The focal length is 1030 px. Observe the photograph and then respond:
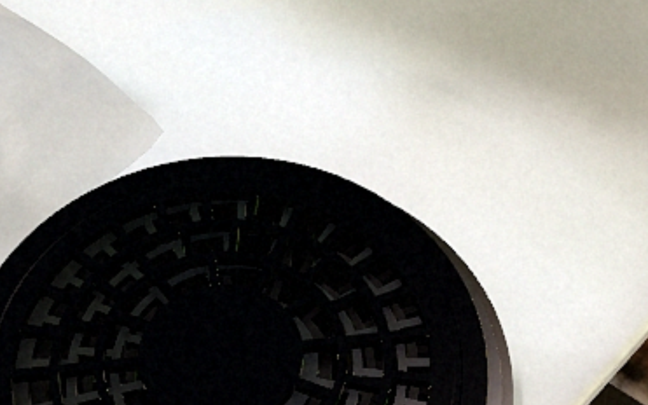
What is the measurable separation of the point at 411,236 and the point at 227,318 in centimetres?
4.2

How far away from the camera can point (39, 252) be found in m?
0.206

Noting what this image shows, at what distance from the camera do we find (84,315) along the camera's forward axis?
7.84 inches

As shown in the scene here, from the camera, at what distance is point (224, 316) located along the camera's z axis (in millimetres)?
197

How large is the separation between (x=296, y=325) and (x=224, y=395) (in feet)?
0.066

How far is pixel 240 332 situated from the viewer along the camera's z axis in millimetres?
194

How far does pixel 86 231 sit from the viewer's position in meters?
0.209

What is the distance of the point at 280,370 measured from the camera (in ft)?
0.621

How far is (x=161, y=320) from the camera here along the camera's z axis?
196mm

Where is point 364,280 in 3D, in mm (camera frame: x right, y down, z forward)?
(8, 15, 203)

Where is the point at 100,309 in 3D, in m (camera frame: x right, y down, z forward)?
(-0.044, 0.021, 0.200)

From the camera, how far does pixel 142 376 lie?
0.616 feet

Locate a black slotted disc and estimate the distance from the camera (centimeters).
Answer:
(234,344), 19.3 centimeters

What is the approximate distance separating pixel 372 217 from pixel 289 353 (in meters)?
0.037
